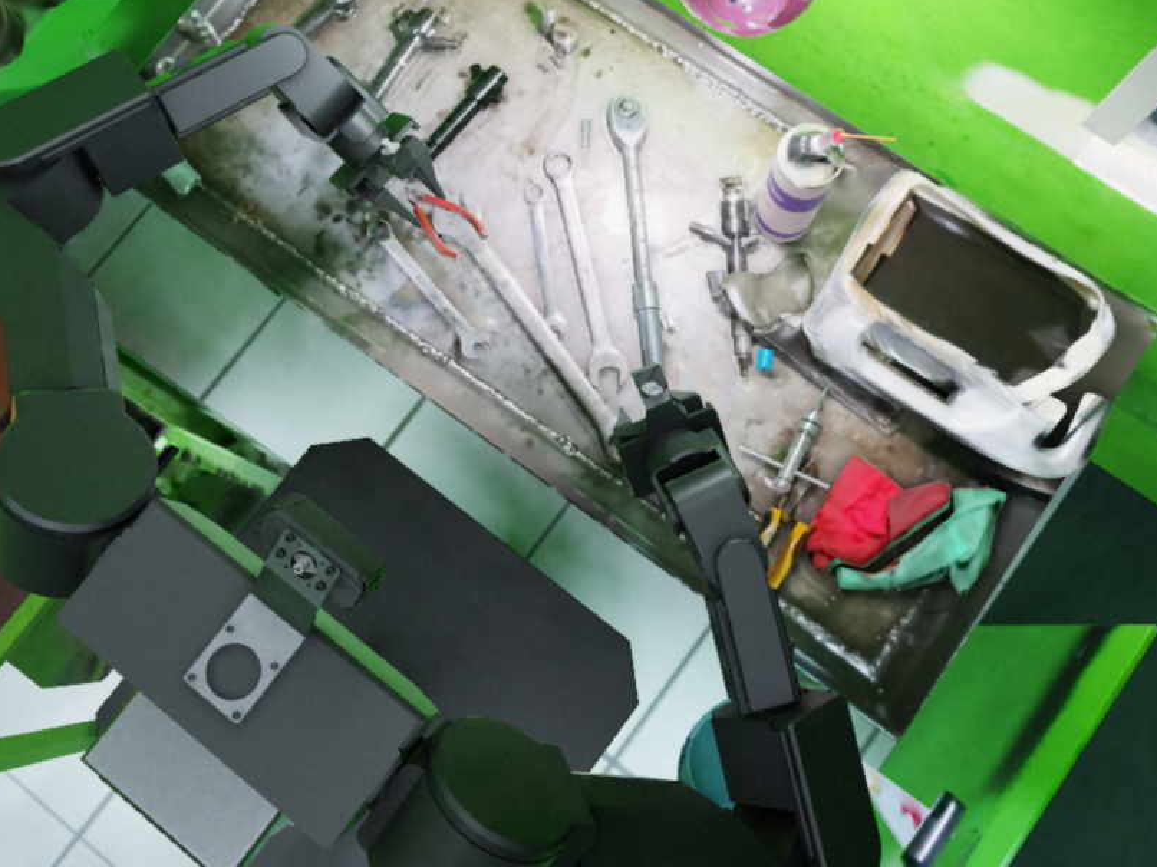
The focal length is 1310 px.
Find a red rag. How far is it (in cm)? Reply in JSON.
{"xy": [850, 526], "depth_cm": 139.5}
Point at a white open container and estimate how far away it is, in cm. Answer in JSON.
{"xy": [932, 263], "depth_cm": 140.4}
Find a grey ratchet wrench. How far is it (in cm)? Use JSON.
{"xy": [628, 132], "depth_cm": 150.3}
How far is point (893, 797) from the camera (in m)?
1.50
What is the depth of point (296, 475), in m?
1.93
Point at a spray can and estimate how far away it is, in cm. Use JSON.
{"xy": [781, 213], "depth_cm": 139.2}
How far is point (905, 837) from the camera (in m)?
1.49
